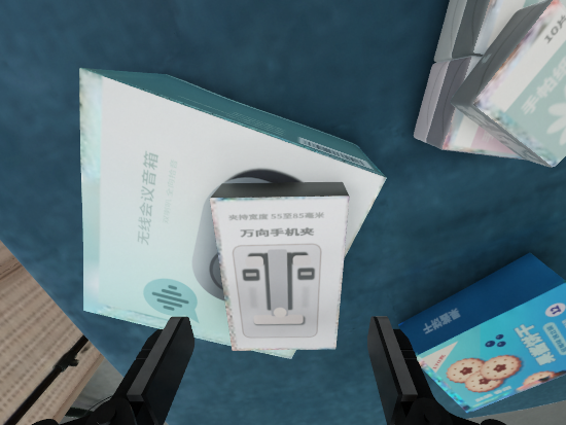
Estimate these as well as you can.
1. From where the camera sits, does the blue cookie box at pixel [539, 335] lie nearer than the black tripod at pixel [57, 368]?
Yep.
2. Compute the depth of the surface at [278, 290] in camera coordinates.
Approx. 155 millimeters.
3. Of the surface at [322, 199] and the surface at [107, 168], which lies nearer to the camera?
The surface at [322, 199].
